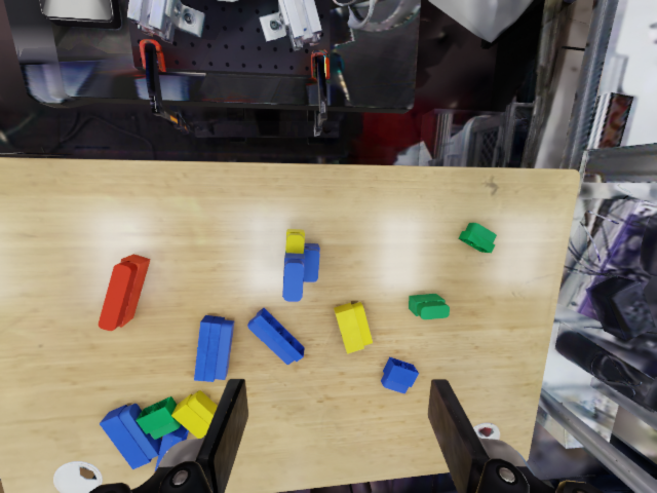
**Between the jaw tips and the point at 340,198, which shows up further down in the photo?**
the jaw tips

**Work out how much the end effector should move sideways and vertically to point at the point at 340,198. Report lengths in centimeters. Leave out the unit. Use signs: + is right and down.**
1.8, -4.3

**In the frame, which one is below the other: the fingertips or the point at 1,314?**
the fingertips

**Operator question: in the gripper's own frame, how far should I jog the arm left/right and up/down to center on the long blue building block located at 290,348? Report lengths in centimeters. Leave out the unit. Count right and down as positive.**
-8.2, 24.8

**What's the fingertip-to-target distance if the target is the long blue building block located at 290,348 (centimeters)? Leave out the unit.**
44.9

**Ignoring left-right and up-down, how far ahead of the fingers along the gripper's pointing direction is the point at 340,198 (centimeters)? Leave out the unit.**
43.3

